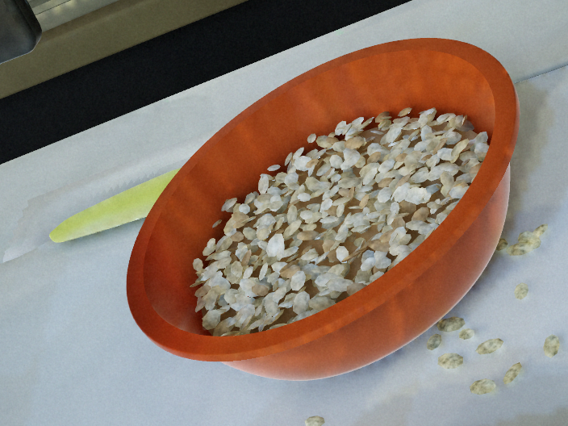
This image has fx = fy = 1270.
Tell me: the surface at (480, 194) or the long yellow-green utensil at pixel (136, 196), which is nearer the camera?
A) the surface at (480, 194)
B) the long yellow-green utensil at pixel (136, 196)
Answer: A
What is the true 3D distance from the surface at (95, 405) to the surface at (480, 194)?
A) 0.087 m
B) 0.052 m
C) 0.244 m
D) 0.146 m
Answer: D
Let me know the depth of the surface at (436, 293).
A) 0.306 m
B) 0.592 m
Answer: A
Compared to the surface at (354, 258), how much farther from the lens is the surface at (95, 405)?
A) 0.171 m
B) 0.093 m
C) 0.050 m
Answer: C
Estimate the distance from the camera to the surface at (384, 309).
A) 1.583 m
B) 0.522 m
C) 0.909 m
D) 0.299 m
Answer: D
